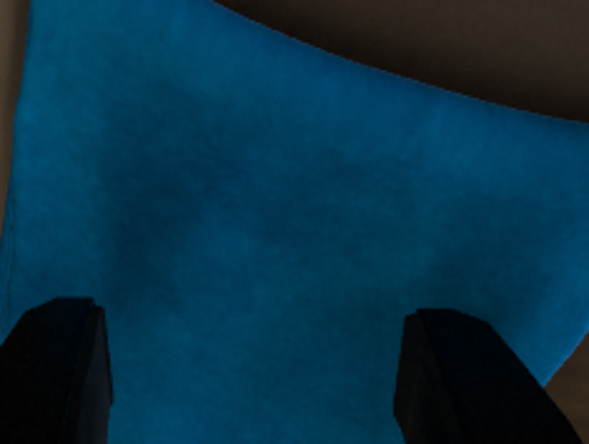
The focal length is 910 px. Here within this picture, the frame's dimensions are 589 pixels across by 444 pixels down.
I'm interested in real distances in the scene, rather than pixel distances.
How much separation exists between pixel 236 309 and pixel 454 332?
0.145 ft

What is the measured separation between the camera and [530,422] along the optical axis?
126 mm

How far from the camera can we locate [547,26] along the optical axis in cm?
15.5

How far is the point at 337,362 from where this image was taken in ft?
0.579

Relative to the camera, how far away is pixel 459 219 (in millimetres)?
155

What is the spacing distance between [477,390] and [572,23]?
0.064 metres

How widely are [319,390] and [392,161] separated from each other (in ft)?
0.180

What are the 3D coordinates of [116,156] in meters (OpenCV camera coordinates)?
(-0.030, -0.011, 0.153)

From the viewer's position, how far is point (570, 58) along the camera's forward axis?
0.520ft

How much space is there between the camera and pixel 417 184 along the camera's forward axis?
15.1 cm

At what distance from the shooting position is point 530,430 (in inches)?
4.91

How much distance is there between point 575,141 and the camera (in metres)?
0.152

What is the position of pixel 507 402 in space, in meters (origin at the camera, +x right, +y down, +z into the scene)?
(0.030, 0.026, 0.130)

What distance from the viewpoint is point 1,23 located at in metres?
0.151

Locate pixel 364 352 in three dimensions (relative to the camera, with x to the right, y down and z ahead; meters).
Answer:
(0.013, 0.025, 0.175)

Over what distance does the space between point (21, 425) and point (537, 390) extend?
7.3 cm

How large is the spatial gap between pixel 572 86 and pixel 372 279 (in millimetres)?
48
